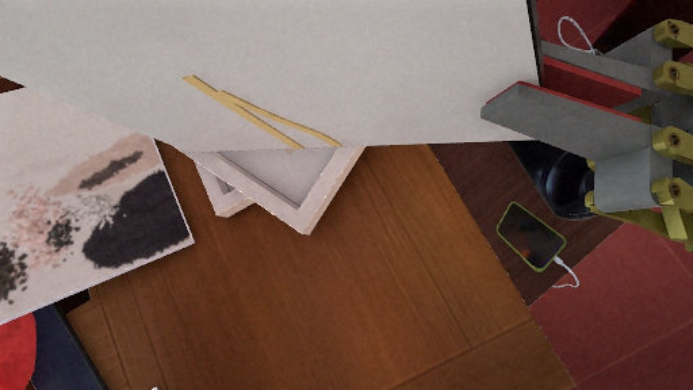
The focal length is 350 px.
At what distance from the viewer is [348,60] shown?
0.453 ft

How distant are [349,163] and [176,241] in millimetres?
217

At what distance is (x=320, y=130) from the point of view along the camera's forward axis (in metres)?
0.22

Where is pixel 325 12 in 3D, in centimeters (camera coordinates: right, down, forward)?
(-0.7, -5.9, 11.4)

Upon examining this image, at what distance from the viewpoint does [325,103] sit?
180 mm

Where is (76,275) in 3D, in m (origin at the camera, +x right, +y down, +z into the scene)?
(-0.280, 0.084, 0.366)

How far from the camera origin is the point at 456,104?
0.514 feet

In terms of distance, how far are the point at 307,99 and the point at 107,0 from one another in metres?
0.09

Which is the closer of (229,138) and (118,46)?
(118,46)

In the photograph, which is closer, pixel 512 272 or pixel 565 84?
pixel 565 84

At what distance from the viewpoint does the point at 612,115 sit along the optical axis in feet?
0.44

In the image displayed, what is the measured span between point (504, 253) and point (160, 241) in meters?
0.54

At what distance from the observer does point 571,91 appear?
14.6cm

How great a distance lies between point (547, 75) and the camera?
139mm

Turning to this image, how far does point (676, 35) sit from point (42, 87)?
34.7cm

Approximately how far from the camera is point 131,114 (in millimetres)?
256

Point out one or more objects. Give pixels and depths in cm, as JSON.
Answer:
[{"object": "green edged electronic gadget", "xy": [521, 237], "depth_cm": 61.5}]

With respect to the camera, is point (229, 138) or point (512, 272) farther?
point (512, 272)
